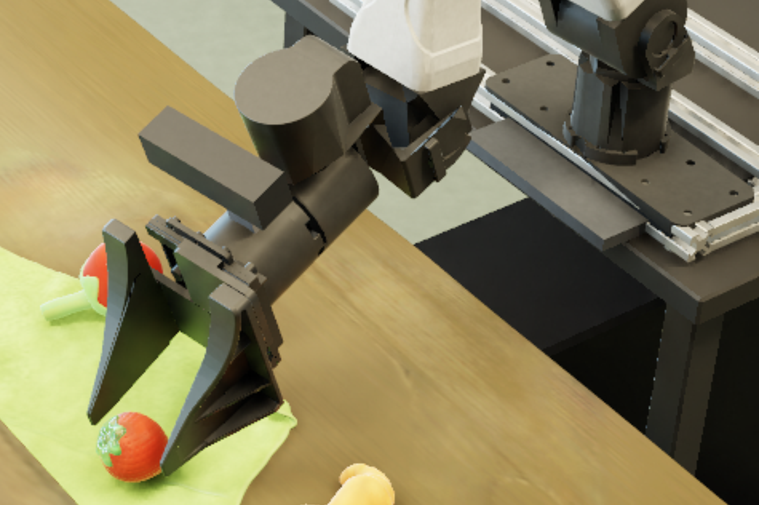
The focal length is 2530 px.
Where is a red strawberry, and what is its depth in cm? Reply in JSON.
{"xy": [136, 437], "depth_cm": 144.2}
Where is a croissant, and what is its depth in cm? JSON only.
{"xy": [360, 493], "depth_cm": 142.5}
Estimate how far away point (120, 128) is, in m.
1.76
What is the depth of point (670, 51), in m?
1.59
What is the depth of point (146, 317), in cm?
147.3
